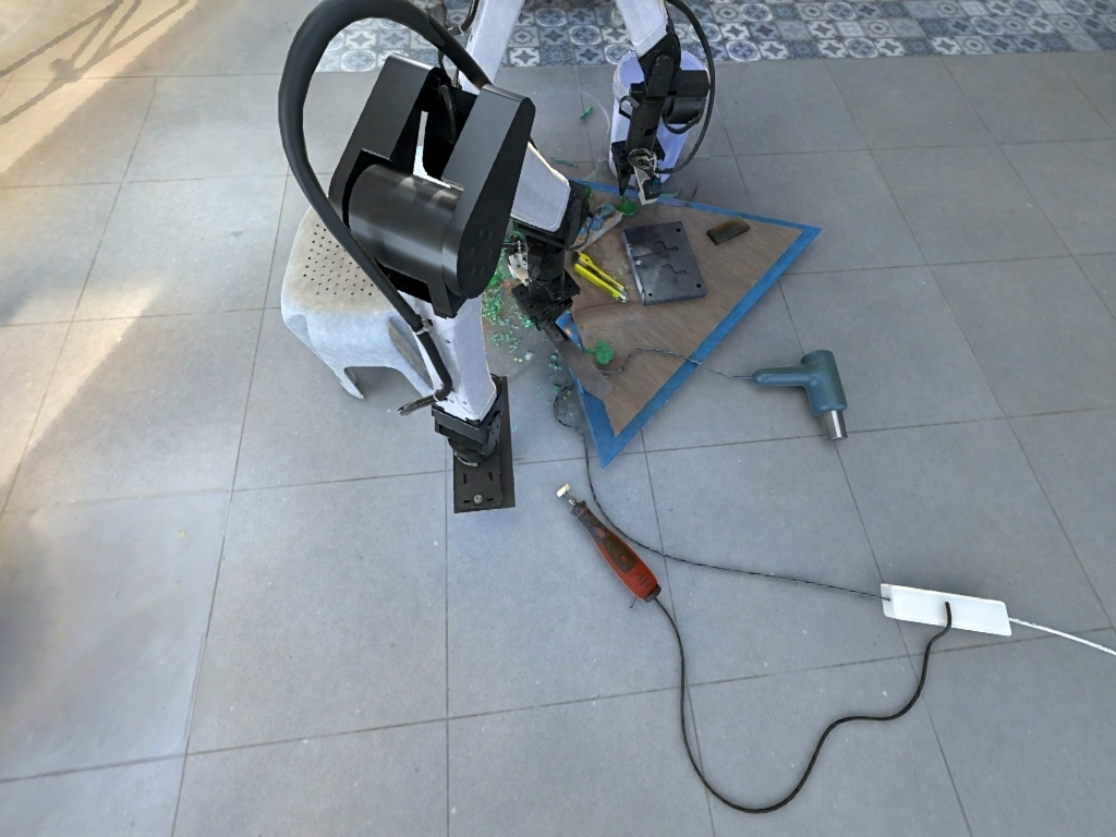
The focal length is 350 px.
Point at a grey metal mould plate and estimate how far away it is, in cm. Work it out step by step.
Location: (666, 267)
Opposite edges: (633, 272), (693, 253)
Size in the image = sqrt((693 - 633)^2 + (272 - 253)^2) = 63 px
Actual size: about 14.5 cm
Distance from the camera = focal length * actual size / size in the image = 350 * 14.5 / 63 = 80.6 cm
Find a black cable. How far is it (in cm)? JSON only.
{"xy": [740, 809], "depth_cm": 54.3}
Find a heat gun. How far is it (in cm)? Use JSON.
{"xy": [813, 376], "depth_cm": 72.6}
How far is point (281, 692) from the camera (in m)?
0.575
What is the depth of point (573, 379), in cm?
74.2
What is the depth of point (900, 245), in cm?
90.4
